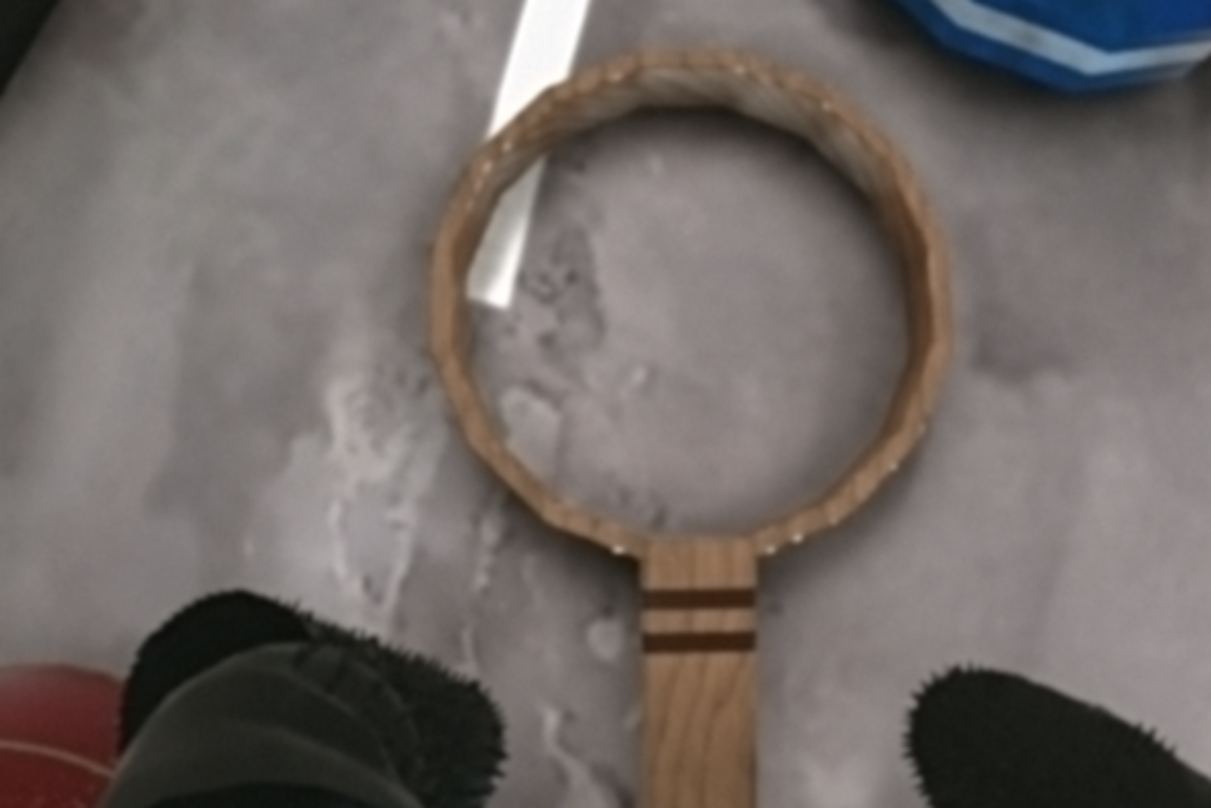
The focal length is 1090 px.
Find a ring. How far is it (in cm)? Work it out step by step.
Position in the image: (703, 764)
Opposite edges: (544, 521), (951, 349)
Span in pixels = √((951 - 544)² + (521 - 349)²) = 442 px
Real span ≈ 6.2 cm
Distance = focal length · real span / span in pixels = 1090 · 6.2 / 442 = 15.3 cm
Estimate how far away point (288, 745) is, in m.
0.06
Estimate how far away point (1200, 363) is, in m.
0.17
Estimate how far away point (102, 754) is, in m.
0.13
